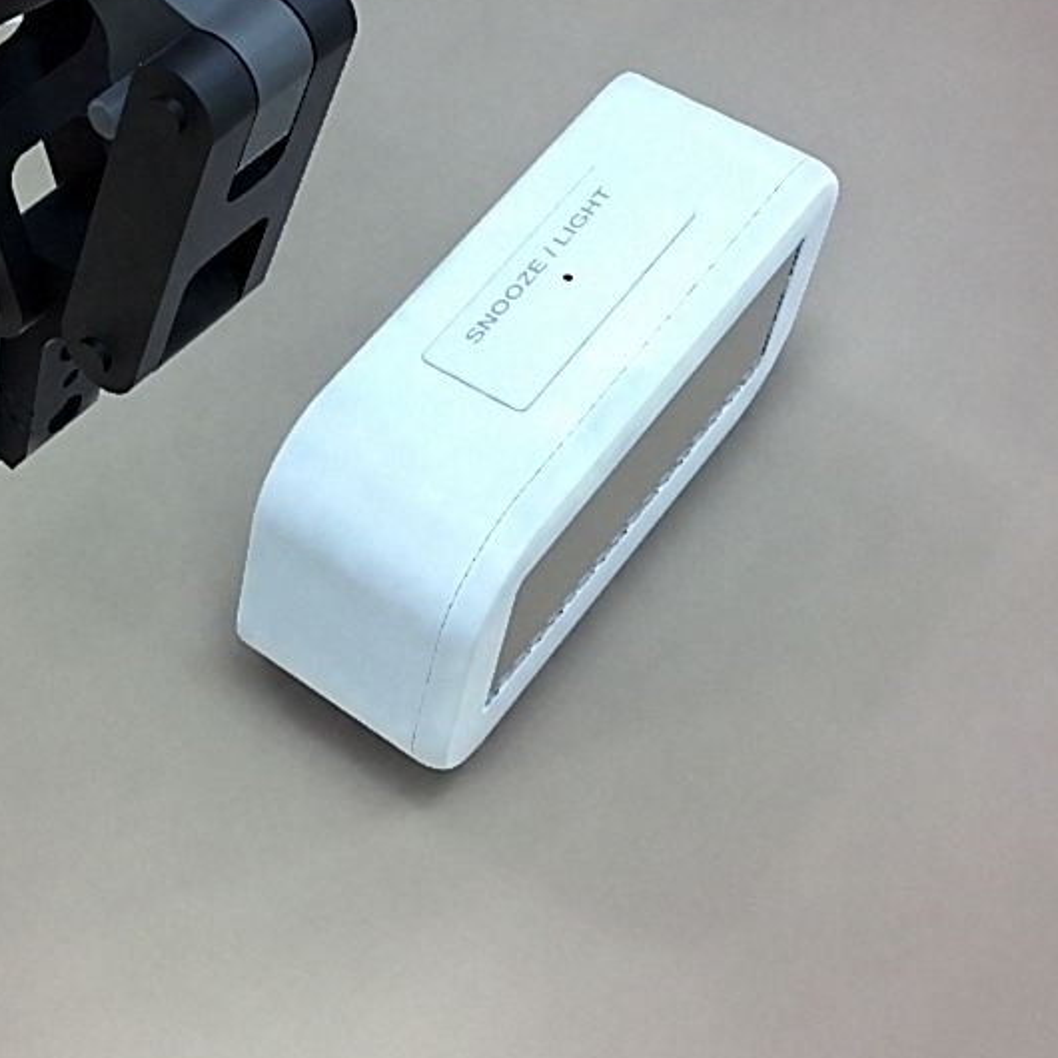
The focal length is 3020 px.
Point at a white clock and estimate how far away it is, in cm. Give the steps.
Pixel: (524, 370)
Endpoints: (307, 684), (749, 127)
Apparent size = sqrt((749 - 307)^2 + (684 - 127)^2) = 711 px
Actual size: about 13.7 cm
Distance = focal length * actual size / apparent size = 3020 * 13.7 / 711 = 58.2 cm
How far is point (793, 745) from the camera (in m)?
0.576
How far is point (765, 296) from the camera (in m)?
0.585
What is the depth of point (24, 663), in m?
0.567
